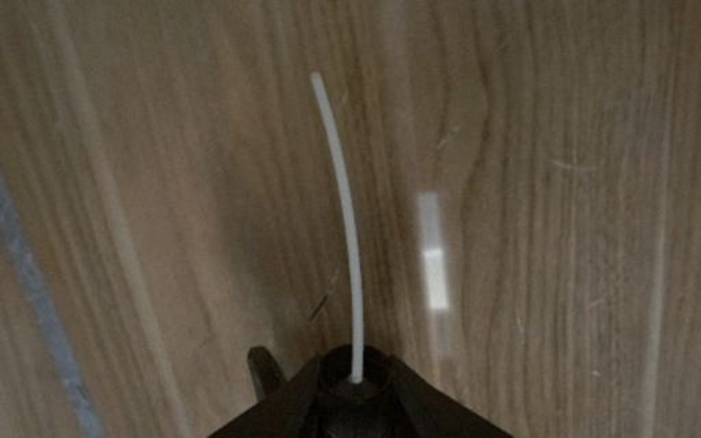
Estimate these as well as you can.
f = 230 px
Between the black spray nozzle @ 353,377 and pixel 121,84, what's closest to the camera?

the black spray nozzle @ 353,377

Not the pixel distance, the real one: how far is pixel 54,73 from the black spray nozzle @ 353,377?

approx. 22.5 cm

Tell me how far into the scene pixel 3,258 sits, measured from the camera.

approx. 15.8 cm

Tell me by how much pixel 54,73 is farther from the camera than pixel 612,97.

approx. 2.9 cm

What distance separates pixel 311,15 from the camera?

approx. 11.1 cm

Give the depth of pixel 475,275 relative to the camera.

approx. 12.3 cm

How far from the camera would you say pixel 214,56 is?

approx. 11.9 cm

